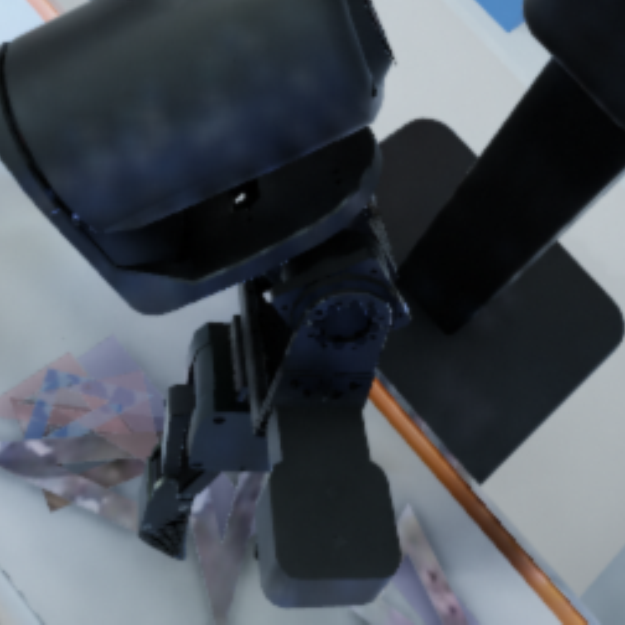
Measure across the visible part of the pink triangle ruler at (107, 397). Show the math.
Real size ≈ 3.9 cm
Opposite edges: (90, 428), (122, 374)
Size in the image = √((122 - 90)² + (428 - 374)²) = 63 px
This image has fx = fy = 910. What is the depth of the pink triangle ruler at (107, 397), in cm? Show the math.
Depth = focal length × real size / size in the image = 910 × 3.9 / 63 = 56.3 cm
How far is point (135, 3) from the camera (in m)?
0.282
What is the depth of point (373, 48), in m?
0.287
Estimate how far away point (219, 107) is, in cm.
27.8
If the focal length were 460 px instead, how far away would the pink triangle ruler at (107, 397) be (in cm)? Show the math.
Depth = focal length × real size / size in the image = 460 × 3.9 / 63 = 28.5 cm
